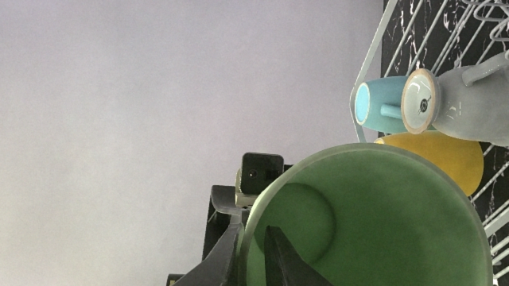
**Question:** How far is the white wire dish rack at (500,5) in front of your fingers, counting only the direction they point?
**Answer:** Something like 288 mm.

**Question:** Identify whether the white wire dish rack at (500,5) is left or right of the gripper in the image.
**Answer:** Right, no doubt.

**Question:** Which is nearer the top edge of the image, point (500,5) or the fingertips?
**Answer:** Point (500,5) is closer to the top edge than the fingertips.

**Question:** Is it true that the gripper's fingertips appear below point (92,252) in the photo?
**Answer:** No.

